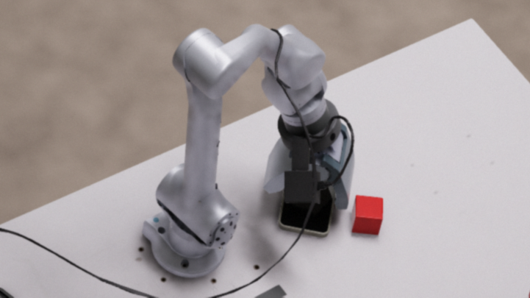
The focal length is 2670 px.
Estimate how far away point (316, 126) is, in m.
3.745
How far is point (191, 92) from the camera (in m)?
3.494
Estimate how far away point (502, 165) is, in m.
4.013
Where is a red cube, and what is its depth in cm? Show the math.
Location: (367, 207)
Edges: (365, 233), (369, 196)
Apparent span = √((369 − 365)² + (233 − 196)²) = 37 px
Real span ≈ 5.5 cm
Depth = focal length × real span ÷ apparent span = 2670 × 5.5 ÷ 37 = 396.9 cm
